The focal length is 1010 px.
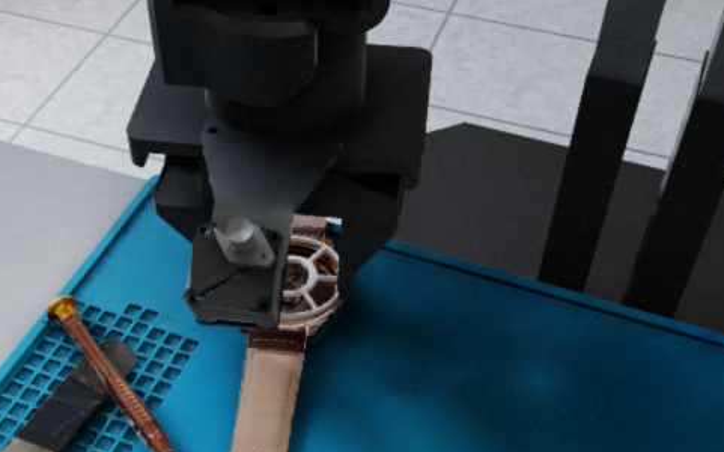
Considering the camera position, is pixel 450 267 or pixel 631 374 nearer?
pixel 631 374

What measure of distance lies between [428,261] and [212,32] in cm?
18.4

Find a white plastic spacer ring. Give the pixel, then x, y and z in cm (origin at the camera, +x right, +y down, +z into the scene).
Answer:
(315, 277), at (-2.0, 2.2, 42.9)

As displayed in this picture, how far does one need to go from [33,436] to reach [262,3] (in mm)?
190

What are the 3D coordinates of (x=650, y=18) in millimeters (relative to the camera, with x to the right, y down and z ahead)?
(241, -173, 870)

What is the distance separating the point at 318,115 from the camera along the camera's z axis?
33.5cm

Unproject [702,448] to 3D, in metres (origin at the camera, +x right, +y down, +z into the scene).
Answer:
(0.130, 0.085, 0.392)

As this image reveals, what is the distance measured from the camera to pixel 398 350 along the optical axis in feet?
1.378

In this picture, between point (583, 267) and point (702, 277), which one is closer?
point (583, 267)

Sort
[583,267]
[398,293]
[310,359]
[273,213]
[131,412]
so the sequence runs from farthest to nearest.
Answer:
[583,267], [398,293], [310,359], [131,412], [273,213]

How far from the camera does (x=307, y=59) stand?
0.309 m

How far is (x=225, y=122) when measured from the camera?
1.125ft

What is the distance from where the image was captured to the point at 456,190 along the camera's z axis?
4.373 feet

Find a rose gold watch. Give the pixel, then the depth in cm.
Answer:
(270, 412), 38.8 cm

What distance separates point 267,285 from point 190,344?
0.487ft

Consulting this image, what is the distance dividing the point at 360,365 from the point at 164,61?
15.7 cm

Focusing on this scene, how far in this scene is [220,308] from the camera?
282mm

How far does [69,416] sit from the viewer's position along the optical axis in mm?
385

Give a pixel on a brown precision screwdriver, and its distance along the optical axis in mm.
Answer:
(130, 404), 382 mm

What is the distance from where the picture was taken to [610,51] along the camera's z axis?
903mm
